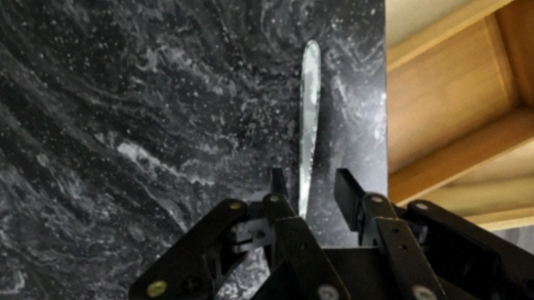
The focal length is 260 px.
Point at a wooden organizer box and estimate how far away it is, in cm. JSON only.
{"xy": [459, 112], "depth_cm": 31.9}
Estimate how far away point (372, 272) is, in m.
0.083
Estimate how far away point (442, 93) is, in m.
0.311
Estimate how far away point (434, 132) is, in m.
0.326
